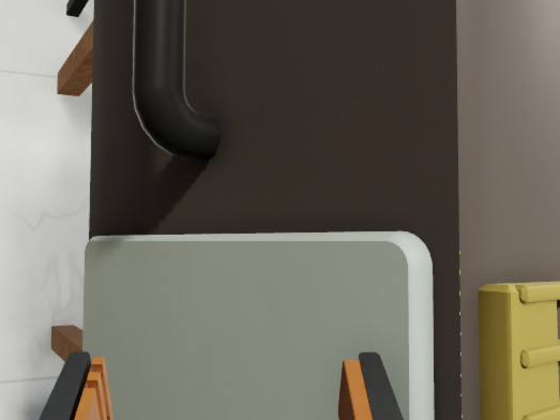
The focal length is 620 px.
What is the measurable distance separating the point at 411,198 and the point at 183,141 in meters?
0.09

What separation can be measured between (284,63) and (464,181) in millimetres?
74

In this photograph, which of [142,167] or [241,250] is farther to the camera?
[142,167]

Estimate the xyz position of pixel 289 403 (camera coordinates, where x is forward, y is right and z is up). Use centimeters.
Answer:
(17.6, 0.3, -5.5)

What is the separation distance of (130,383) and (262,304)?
9.4 cm

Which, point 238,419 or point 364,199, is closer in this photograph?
point 364,199

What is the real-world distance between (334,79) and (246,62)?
0.04 m

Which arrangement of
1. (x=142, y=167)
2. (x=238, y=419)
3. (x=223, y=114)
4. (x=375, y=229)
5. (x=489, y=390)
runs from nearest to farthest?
(x=489, y=390)
(x=375, y=229)
(x=238, y=419)
(x=223, y=114)
(x=142, y=167)

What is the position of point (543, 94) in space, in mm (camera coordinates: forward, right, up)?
(156, 64, 28)

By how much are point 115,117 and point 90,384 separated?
0.635ft

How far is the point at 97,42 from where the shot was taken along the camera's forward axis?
0.30 metres

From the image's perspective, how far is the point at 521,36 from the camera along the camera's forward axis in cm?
15.2

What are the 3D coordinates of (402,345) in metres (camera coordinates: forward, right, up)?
(0.147, 0.028, -0.032)

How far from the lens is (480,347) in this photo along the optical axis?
0.465 feet

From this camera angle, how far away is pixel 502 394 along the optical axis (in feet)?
0.45

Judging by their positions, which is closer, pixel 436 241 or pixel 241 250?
pixel 436 241

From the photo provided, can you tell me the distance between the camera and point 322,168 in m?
0.18

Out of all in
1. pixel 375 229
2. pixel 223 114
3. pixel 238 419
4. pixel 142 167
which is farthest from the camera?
pixel 142 167

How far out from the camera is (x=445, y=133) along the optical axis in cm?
14.7

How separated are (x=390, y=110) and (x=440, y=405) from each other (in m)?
0.07

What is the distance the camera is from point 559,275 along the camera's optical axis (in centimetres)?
15.6

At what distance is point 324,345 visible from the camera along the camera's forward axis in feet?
0.55

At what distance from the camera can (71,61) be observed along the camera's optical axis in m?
1.10
